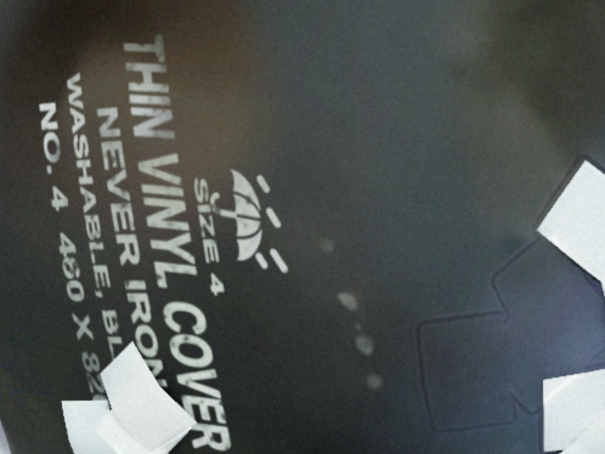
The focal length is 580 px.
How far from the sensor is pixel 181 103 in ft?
0.510

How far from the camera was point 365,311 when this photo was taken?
5.81 inches

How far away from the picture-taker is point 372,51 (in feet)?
0.461

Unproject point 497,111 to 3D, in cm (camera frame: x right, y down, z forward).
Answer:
(4.8, -2.9, 13.4)

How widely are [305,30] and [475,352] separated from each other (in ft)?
0.310

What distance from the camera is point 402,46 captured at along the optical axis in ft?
0.454

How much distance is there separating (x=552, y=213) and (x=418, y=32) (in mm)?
56

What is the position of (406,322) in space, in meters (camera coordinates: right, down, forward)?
(0.027, 0.025, 0.145)

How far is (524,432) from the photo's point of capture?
0.139m

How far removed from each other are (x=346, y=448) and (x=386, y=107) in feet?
0.306

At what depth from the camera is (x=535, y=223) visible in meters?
0.134

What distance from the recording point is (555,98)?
0.130 meters

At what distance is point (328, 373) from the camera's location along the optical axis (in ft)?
0.498

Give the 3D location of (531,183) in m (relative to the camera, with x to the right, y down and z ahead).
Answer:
(0.056, -0.011, 0.133)

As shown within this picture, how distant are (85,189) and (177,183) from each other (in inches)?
1.28

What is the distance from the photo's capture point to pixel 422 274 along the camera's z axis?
5.62 inches

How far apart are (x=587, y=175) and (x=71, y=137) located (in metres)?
0.147
